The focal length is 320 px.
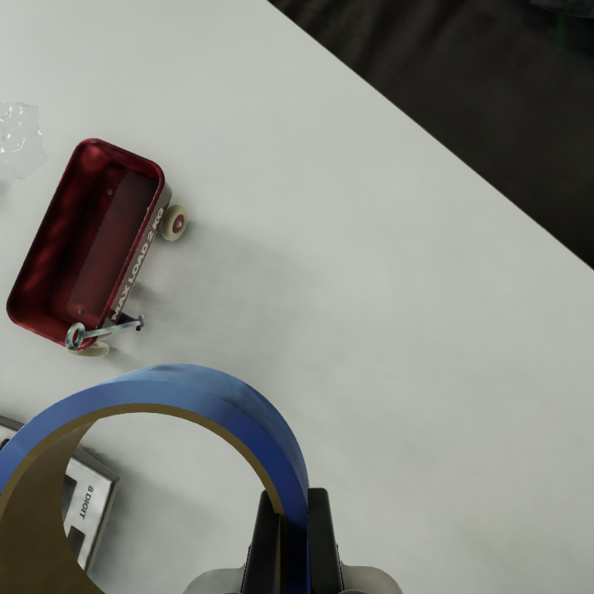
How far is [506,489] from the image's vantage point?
0.185 metres

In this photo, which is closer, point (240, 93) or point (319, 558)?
point (319, 558)

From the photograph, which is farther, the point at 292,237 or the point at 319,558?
the point at 292,237

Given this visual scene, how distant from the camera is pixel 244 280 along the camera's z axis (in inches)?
7.65

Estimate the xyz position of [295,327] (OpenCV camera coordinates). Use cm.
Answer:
(-0.1, 1.8, 19.2)

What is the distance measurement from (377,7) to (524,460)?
0.518m

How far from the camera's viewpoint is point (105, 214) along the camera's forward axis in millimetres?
175

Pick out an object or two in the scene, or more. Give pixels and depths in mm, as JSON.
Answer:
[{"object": "red toy wagon", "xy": [107, 242], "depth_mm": 174}]

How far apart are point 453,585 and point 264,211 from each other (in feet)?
0.809

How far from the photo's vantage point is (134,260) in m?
0.161

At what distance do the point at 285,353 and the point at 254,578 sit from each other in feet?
0.423

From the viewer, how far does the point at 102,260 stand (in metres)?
0.174

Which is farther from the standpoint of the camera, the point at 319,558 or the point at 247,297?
the point at 247,297

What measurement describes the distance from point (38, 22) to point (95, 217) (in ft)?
0.478

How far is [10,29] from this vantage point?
0.204m

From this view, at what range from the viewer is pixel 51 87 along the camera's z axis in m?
0.202

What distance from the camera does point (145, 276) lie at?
0.197m

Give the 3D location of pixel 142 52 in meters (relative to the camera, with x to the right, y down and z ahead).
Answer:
(-0.097, -0.154, 0.200)
